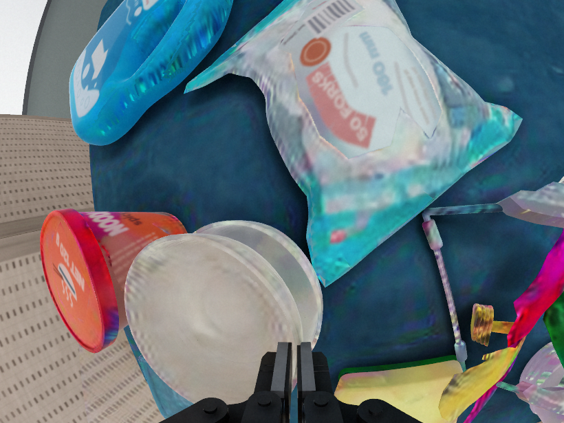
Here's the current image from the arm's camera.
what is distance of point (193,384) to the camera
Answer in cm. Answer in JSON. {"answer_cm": 15.4}
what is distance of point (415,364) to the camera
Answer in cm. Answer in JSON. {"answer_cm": 17.8}
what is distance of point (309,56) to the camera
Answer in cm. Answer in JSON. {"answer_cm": 15.0}
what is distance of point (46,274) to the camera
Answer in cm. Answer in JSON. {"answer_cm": 17.3}
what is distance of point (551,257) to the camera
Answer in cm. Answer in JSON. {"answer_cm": 10.2}
